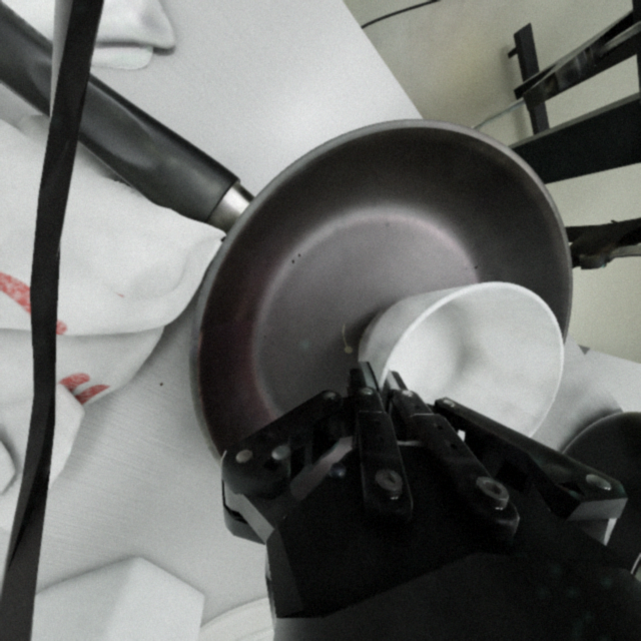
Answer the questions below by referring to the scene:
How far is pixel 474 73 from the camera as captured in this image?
3.645ft

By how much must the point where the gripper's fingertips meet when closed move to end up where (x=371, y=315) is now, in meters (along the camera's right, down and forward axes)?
(0.013, -0.041, 0.059)

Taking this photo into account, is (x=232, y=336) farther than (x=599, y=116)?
No

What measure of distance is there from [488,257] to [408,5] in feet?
4.665

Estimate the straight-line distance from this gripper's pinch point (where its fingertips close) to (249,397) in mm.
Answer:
102

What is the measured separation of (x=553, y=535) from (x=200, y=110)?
0.253 meters

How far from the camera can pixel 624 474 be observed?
0.973 feet

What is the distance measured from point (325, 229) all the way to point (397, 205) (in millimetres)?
64

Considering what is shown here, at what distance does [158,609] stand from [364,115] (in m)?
0.446

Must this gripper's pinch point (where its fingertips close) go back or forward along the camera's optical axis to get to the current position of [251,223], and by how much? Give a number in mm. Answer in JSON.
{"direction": "back", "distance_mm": 27}

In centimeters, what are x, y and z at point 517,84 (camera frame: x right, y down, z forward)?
(93.9, -112.5, 117.5)

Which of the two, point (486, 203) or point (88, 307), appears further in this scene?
point (486, 203)

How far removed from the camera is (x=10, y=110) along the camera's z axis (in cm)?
13.8

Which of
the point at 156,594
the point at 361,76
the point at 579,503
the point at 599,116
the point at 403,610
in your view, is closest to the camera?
the point at 403,610

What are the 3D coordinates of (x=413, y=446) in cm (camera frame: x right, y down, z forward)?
(3.4, 4.5, 8.9)

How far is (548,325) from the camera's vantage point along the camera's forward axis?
0.504ft

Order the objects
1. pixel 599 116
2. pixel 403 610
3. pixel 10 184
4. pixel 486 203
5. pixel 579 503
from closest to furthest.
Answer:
pixel 403 610 → pixel 579 503 → pixel 10 184 → pixel 486 203 → pixel 599 116

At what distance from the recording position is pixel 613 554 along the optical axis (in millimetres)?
58

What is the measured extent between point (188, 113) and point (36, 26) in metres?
0.071

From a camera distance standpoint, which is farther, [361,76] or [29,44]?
[361,76]

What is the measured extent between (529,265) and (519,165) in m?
0.093

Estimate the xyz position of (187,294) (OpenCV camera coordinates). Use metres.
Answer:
(-0.073, -0.014, 0.135)

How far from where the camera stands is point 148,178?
0.370ft

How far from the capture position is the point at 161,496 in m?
0.220

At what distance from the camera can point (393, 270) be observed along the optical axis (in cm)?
21.9

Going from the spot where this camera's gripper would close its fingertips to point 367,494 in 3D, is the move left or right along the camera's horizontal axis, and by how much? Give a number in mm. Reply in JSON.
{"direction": "left", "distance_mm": 21}

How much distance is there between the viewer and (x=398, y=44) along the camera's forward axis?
3.297 ft
